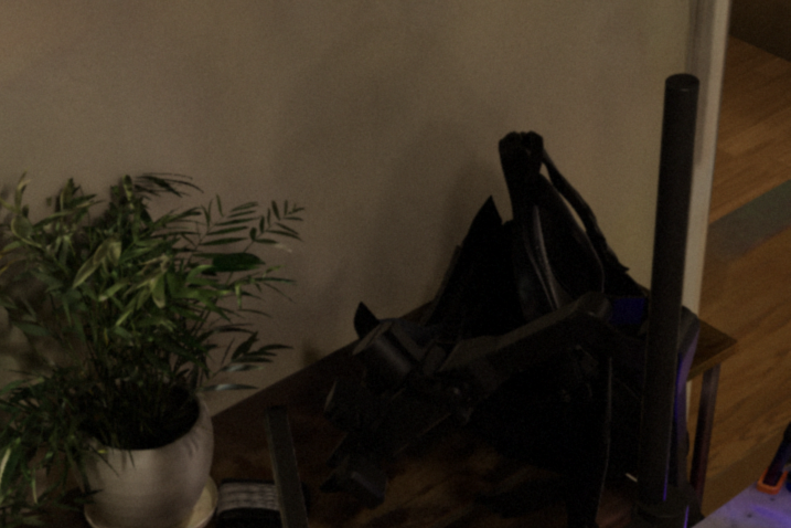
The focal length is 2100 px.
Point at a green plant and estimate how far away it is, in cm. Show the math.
Location: (118, 446)
Edges: (98, 512), (128, 174)
Size in pixels = √((128 − 98)² + (512 − 174)²) = 339 px
Physical size ≈ 41.1 cm
Depth = focal length × physical size ÷ size in pixels = 2100 × 41.1 ÷ 339 = 254.6 cm
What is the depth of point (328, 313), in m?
2.887
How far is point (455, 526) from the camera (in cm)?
307.6
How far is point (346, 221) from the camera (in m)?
2.820
